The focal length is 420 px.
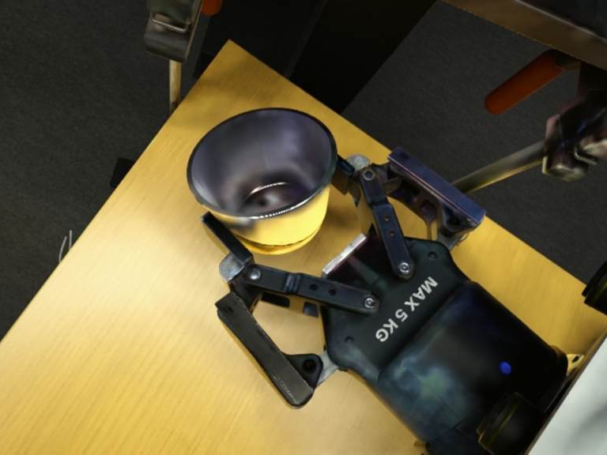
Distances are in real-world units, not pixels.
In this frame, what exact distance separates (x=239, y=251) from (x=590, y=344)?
0.352 m

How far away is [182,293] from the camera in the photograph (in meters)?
0.297

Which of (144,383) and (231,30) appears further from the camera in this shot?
(231,30)

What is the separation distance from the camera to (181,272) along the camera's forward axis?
0.299m

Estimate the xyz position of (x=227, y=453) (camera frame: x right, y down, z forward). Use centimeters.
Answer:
(-5.2, 15.3, 28.6)

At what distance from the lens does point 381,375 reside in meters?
0.190

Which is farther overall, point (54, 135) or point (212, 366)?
point (54, 135)

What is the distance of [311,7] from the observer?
108.8 cm

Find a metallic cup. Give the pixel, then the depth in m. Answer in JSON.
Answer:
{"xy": [289, 157], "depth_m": 0.264}

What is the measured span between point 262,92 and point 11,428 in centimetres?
28.6

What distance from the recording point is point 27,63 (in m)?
0.992

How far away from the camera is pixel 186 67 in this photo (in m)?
1.103

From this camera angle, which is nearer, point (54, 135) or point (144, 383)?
point (144, 383)

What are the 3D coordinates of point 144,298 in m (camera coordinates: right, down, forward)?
(-0.109, 0.049, 0.289)

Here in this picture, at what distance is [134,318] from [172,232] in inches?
2.52

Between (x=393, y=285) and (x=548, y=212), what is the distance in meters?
1.358

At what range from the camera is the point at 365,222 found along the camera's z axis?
239mm

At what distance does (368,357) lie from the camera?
19.6cm
